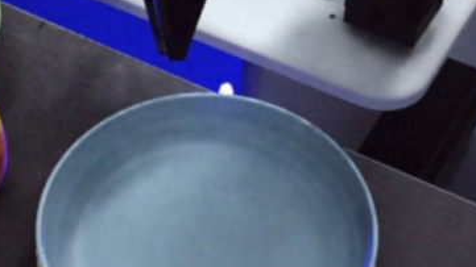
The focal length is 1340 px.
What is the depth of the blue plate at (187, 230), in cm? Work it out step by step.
Real span ≈ 19.9 cm
Edge pixels: (35, 226), (378, 226)
Span in pixels = 378 − 35 = 343 px
Distance from the camera = focal length × real span / span in pixels = 1340 × 19.9 / 343 = 77.7 cm
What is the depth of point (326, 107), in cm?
146.6
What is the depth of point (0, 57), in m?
0.925
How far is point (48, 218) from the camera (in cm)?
78.4
